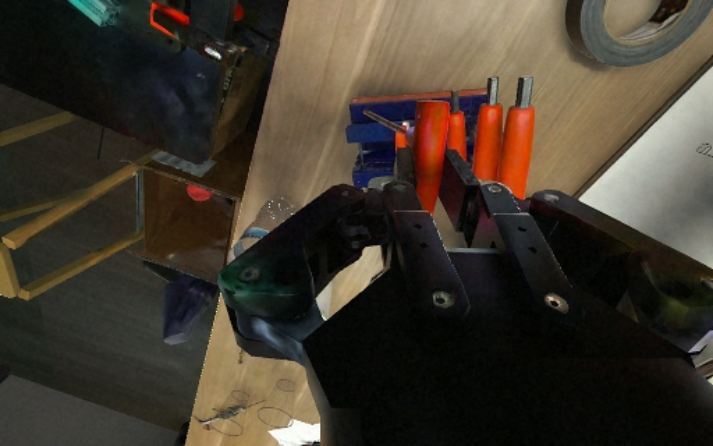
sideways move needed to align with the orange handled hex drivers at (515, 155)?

right: 93 mm

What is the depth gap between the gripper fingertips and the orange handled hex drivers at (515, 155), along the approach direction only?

roughly 110 mm

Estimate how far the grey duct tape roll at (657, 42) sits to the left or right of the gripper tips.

right: 294 mm

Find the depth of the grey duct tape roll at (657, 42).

roughly 388 mm

